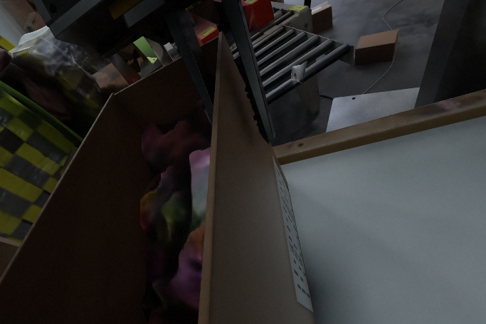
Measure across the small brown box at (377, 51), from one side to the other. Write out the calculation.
Real size ≈ 17.6 cm
Edge pixels: (375, 33), (379, 62)
Size in the image = √((379 - 375)² + (62 - 33)²) = 29 px
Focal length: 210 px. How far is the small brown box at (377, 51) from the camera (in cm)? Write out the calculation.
Depth = focal length × real size / size in the image = 210 × 17.6 / 29 = 127.4 cm
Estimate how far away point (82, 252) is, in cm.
12.2
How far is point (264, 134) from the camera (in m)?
0.13
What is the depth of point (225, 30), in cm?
101.2
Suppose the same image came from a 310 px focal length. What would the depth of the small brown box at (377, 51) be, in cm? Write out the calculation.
Depth = focal length × real size / size in the image = 310 × 17.6 / 29 = 188.1 cm
